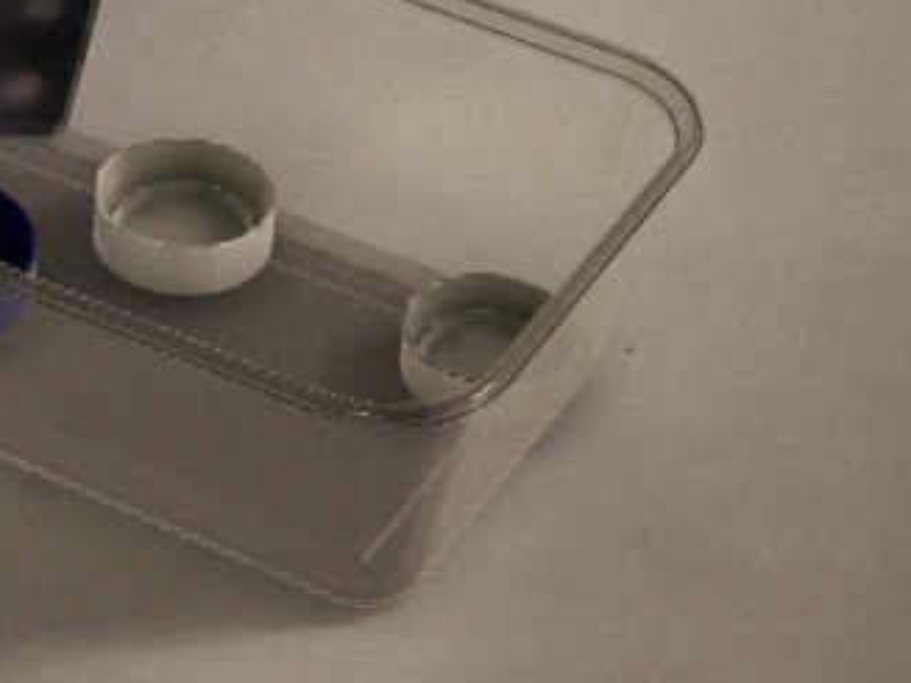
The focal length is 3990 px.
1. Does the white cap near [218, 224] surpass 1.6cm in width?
yes
